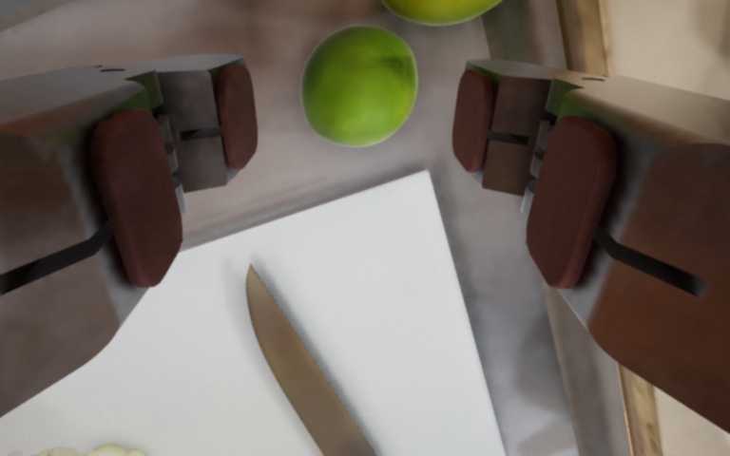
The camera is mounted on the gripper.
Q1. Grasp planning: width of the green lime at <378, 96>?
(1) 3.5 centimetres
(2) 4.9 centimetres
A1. 2

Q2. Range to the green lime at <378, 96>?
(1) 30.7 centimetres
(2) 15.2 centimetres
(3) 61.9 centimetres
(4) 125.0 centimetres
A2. 2

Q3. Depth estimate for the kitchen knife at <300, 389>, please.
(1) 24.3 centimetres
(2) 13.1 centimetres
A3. 1

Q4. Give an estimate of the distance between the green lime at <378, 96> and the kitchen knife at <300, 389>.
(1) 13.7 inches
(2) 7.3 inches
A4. 2

